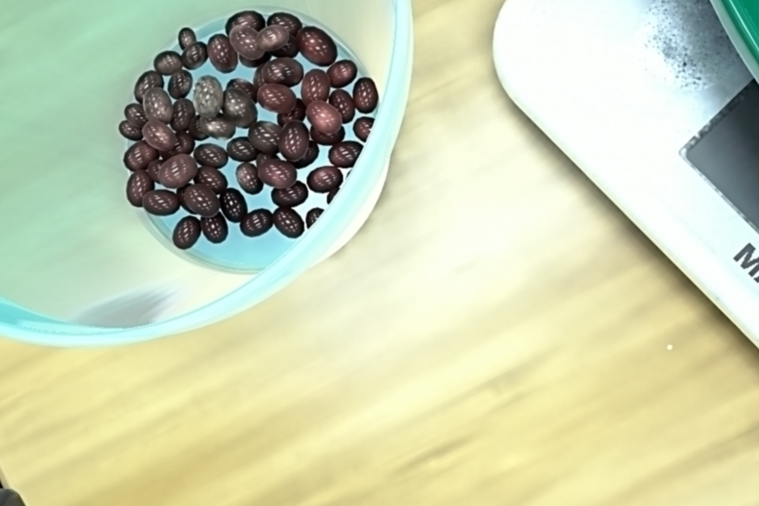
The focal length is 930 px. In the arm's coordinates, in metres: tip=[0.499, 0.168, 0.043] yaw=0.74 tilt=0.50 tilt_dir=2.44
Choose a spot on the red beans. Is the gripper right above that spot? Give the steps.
Red beans: at (319, 93)
Going straight down, the gripper lands at: (510, 396)
Error right in the image ≈ -0.036 m
Error up in the image ≈ 0.059 m
Image right, in the arm's axes = (cos(yaw), sin(yaw)) = (cos(0.74), sin(0.74)) = (0.738, 0.674)
Image up, in the arm's axes = (-sin(yaw), cos(yaw)) = (-0.674, 0.738)
Move = error right × image right + error up × image up = -0.036 × (0.738, 0.674) + 0.059 × (-0.674, 0.738) = (-0.066, 0.019) m
New position = tip + move = (0.499, 0.168) + (-0.066, 0.019) = (0.433, 0.187) m
Distance to move = √((-0.066)² + 0.019²) = 0.069 m
Lined up (within 0.02 m)? 0.069 ≥ 0.02, so no
